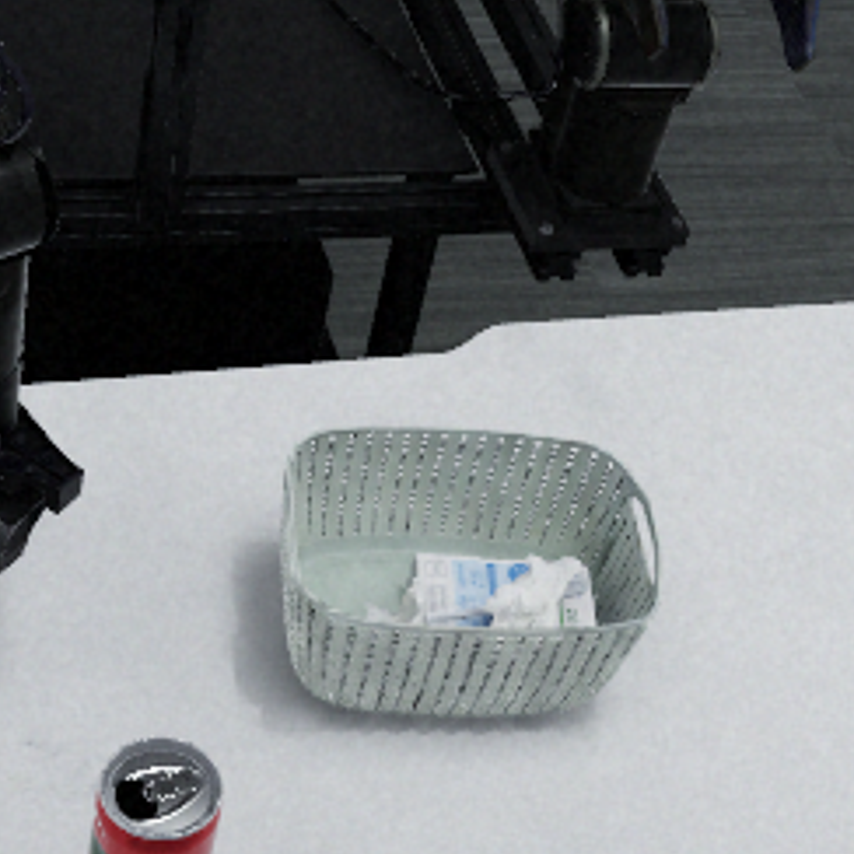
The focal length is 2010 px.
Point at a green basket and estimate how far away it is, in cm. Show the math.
Location: (320, 649)
Edges: (283, 572), (660, 572)
Apparent size = 660 - 283 = 377 px
Physical size ≈ 22.1 cm
Distance from the camera = focal length * physical size / apparent size = 2010 * 22.1 / 377 = 117.8 cm
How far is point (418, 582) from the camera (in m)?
1.130
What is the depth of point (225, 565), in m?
1.196
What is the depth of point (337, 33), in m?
1.631
